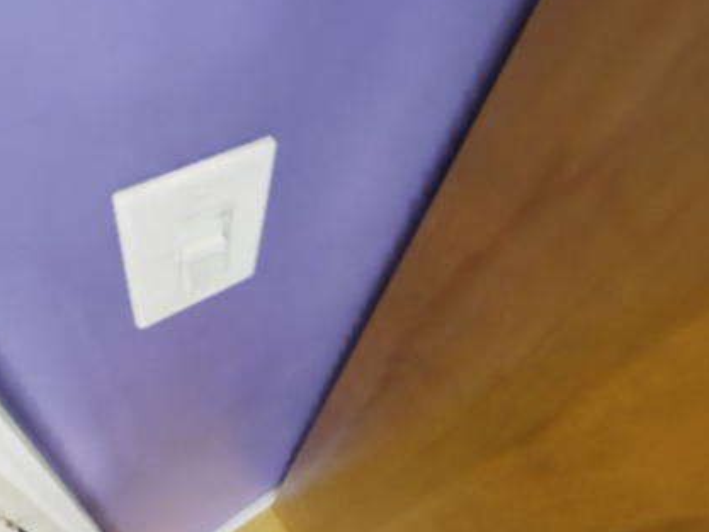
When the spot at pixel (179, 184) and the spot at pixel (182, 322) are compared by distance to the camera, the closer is the spot at pixel (179, 184).
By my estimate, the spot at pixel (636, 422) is 369 mm from the camera.
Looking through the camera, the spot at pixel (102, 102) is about 203 mm away.
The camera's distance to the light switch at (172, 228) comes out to 274 mm.
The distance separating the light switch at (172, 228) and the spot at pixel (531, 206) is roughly 215 mm.
